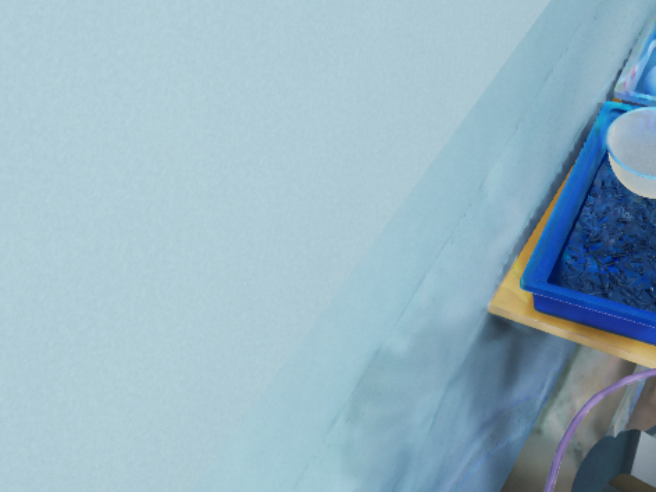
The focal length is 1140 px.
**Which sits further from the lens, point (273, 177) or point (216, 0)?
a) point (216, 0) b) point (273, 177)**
b

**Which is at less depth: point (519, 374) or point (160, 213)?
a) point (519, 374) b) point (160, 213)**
b

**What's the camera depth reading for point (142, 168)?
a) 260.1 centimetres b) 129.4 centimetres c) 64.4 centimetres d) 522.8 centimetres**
c

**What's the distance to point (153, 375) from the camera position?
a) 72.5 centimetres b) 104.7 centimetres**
a

